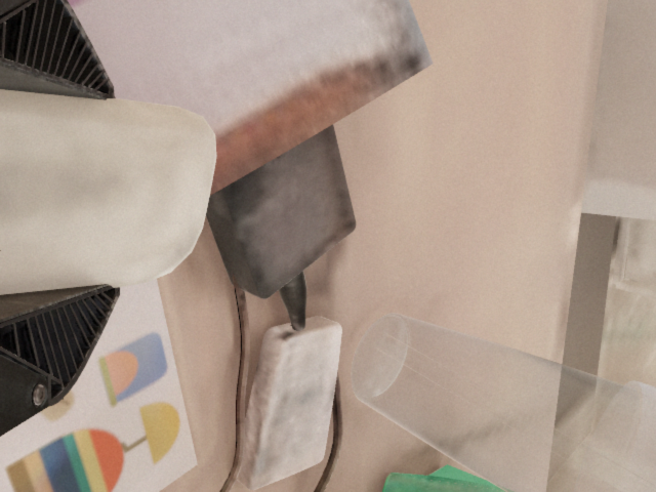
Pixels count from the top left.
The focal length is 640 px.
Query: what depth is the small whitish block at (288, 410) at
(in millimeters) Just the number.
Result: 387
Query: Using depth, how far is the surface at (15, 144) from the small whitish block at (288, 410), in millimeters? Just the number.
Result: 262
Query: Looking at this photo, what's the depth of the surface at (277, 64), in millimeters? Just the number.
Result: 287
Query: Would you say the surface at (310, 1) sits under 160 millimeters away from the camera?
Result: no
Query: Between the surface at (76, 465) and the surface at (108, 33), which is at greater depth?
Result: surface at (76, 465)
